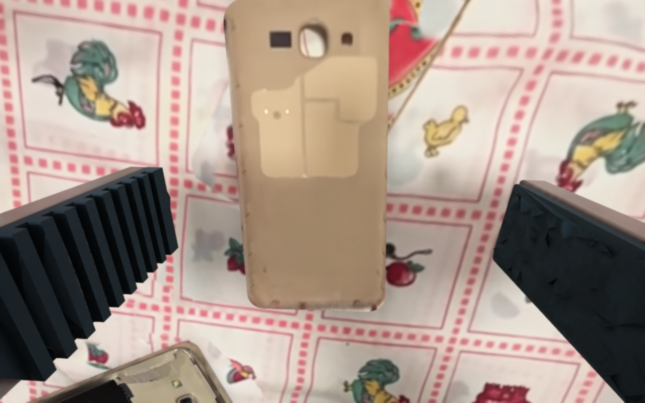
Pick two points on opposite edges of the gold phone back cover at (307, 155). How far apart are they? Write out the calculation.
Actual size ≈ 7.6 cm
Endpoints: (235, 155), (387, 155)
Size in the image = 387 - 235 = 152 px
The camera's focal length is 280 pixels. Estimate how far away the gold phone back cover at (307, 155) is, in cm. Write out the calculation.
Distance = focal length * actual size / size in the image = 280 * 7.6 / 152 = 14.0 cm
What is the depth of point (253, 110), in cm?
13.8
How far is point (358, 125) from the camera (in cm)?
13.8
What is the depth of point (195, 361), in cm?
16.4
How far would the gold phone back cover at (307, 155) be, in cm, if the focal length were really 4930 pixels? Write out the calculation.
Distance = focal length * actual size / size in the image = 4930 * 7.6 / 152 = 246.5 cm
